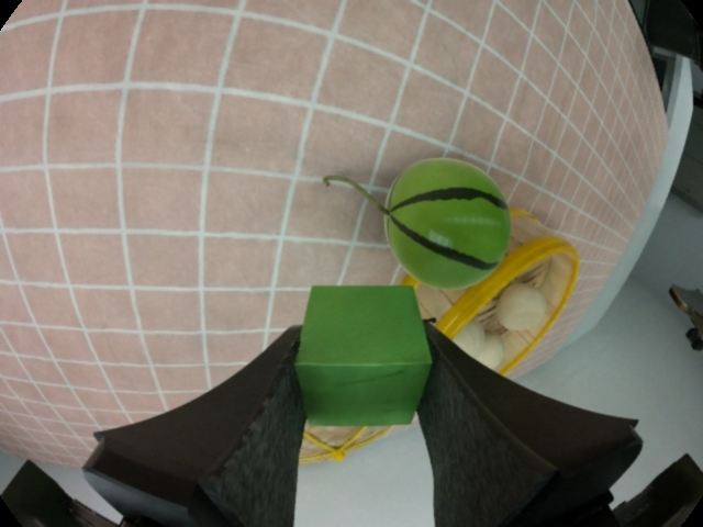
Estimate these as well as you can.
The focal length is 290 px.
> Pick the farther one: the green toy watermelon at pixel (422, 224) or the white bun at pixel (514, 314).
That's the white bun.
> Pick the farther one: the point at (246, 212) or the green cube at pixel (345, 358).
That's the point at (246, 212).
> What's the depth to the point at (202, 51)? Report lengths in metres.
Close to 0.095 m.
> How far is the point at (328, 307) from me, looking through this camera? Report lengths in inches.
It's 3.3 in away.
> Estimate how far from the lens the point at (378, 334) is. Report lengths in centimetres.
Maybe 7.5 cm.
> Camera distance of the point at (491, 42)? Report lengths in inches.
About 5.5 in from the camera.
